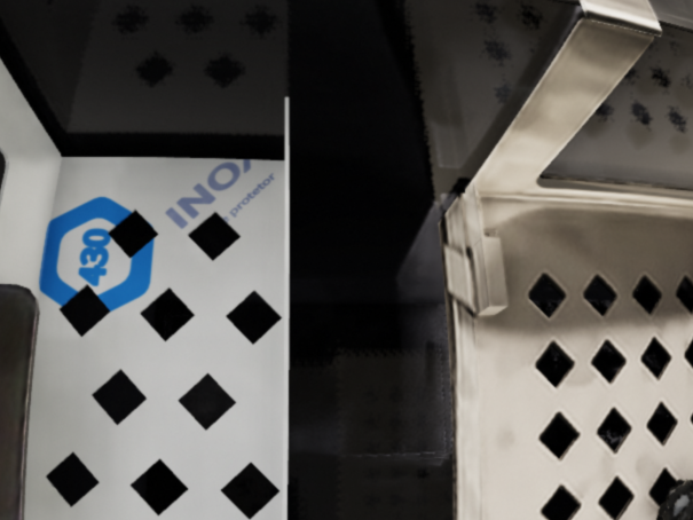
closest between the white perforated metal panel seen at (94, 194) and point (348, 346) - The white perforated metal panel seen at (94, 194).
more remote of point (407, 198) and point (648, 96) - Point (407, 198).
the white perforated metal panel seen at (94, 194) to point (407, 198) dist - 0.136 metres.
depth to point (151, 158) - 0.195 metres.
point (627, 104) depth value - 0.182 metres.
